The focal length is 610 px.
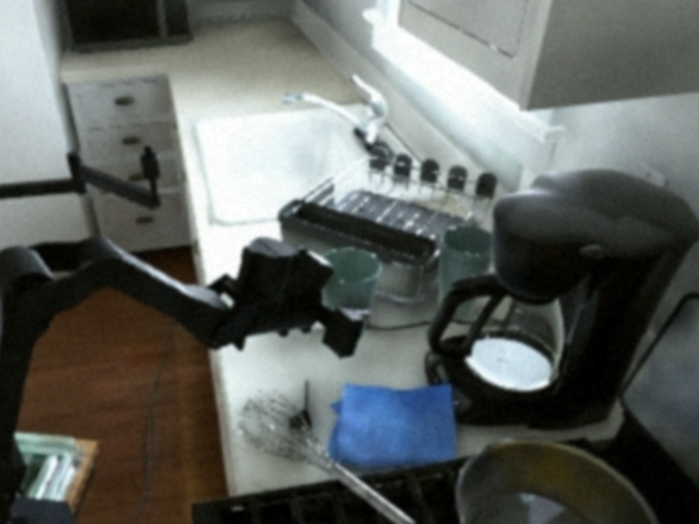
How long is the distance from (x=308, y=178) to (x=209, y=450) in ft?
3.08

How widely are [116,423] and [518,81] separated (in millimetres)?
1801

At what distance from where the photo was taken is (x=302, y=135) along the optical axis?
1.90 m

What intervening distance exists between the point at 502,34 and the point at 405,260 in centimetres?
44.4

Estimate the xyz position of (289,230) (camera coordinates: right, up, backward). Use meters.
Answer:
(-0.120, 0.057, -1.135)

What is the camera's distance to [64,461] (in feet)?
2.93

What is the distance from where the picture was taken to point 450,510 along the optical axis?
79.4 cm

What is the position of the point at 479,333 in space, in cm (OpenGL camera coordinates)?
(17.8, -10.6, -92.0)

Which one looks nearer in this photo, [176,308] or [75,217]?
[176,308]

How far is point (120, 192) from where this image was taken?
0.89m

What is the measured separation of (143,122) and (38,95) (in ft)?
1.45

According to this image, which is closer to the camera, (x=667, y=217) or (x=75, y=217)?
(x=667, y=217)

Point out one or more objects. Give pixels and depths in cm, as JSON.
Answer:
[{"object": "coffee maker", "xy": [574, 232], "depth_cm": 77.2}, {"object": "blue cloth", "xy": [405, 436], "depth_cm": 88.3}, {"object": "dish rack", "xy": [403, 291], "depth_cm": 108.9}, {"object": "steel pot", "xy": [588, 512], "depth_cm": 73.0}, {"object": "glass coffee carafe", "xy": [506, 349], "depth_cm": 89.2}]

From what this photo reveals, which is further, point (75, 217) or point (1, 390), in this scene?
point (75, 217)

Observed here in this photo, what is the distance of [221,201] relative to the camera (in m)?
1.40

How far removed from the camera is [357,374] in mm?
983

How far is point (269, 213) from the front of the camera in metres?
1.37

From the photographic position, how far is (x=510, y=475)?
0.75 meters
